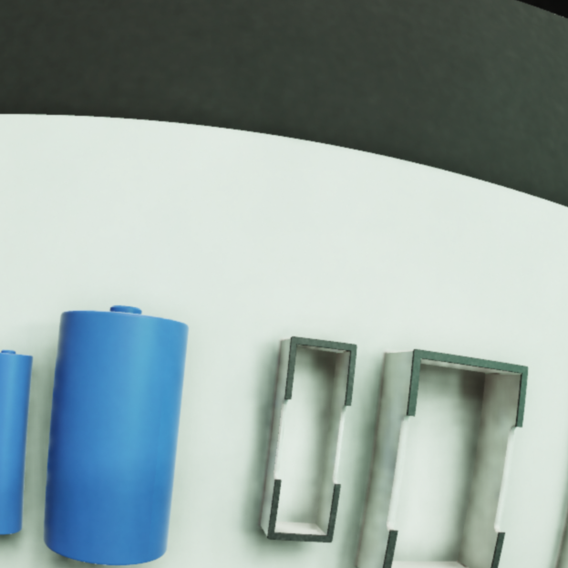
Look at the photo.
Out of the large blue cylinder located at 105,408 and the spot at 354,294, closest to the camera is the large blue cylinder located at 105,408.
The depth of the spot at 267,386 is 0.155 m.
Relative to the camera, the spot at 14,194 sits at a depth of 0.148 m.
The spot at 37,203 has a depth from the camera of 0.149 m.
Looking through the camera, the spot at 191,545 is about 0.143 m away.
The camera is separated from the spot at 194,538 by 0.143 m.
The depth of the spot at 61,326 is 0.123 m.
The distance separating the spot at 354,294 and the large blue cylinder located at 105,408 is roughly 0.082 m.
